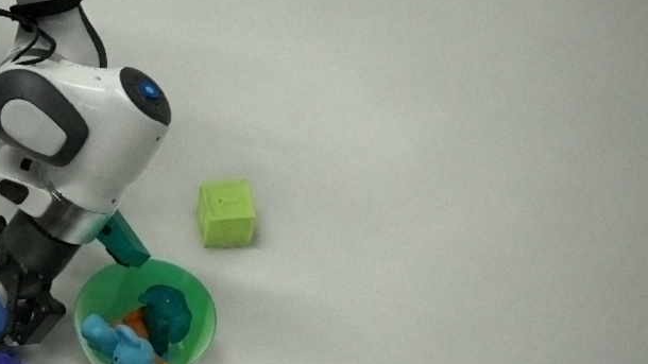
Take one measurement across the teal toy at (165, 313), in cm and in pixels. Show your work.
Physical size ≈ 6.7 cm
Endpoints: (155, 284), (175, 343)
Apparent size = sqrt((175 - 155)^2 + (343 - 284)^2) = 62 px
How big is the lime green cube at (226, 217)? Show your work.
Physical size ≈ 7.5 cm
Endpoints: (222, 180), (229, 246)
Apparent size = sqrt((229 - 222)^2 + (246 - 180)^2) = 66 px
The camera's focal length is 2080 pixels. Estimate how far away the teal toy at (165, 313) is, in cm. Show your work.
Depth = focal length * physical size / apparent size = 2080 * 6.7 / 62 = 224.8 cm
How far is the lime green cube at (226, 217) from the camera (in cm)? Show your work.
Depth = focal length * physical size / apparent size = 2080 * 7.5 / 66 = 236.4 cm
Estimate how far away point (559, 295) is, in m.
2.37
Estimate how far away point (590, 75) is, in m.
2.58
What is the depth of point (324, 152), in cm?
245.7
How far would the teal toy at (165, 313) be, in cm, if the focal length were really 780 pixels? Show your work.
Depth = focal length * physical size / apparent size = 780 * 6.7 / 62 = 84.3 cm
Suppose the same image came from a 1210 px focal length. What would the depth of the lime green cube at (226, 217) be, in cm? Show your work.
Depth = focal length * physical size / apparent size = 1210 * 7.5 / 66 = 137.5 cm
